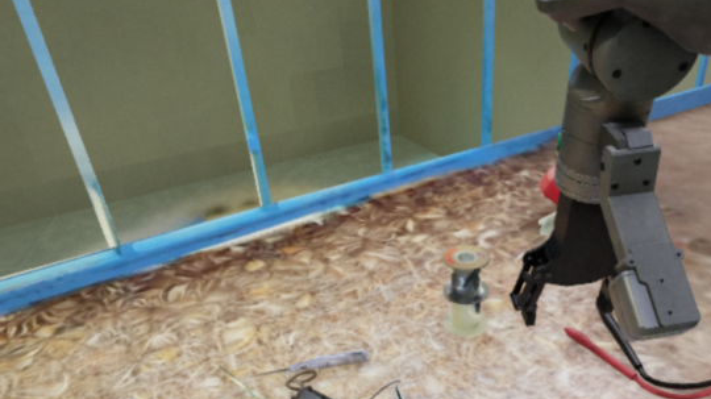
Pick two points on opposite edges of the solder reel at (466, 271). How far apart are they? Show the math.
Real size ≈ 6.6 cm
Edges: (466, 245), (466, 303)
Size in the image = 303 − 245 = 58 px
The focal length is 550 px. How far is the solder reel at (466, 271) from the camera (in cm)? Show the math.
Depth = focal length × real size / size in the image = 550 × 6.6 / 58 = 62.6 cm
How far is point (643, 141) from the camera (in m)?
0.342
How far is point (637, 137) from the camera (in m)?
0.343
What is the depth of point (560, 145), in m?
0.401
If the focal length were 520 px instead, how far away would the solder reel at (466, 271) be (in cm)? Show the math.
Depth = focal length × real size / size in the image = 520 × 6.6 / 58 = 59.2 cm
